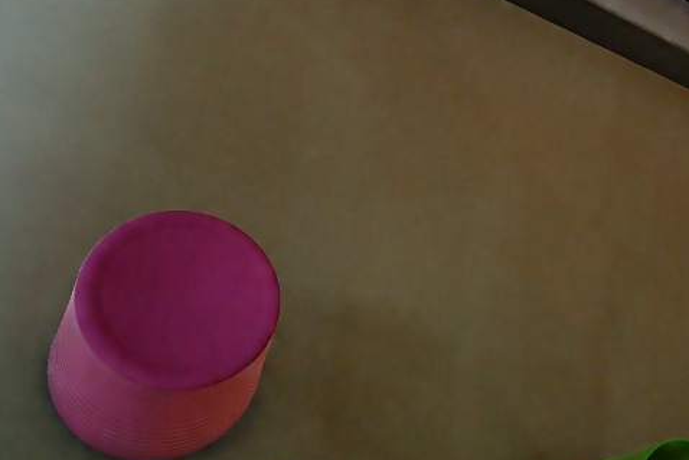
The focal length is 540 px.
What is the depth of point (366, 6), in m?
0.349
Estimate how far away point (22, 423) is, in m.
0.190
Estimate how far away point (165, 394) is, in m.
0.143
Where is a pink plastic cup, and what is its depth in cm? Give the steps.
Pixel: (170, 283)
Edges: (69, 300), (260, 373)
Apparent size = √((260 − 69)² + (373 − 300)²) = 204 px
Physical size ≈ 5.6 cm
Depth = focal length × physical size / apparent size = 540 × 5.6 / 204 = 14.8 cm
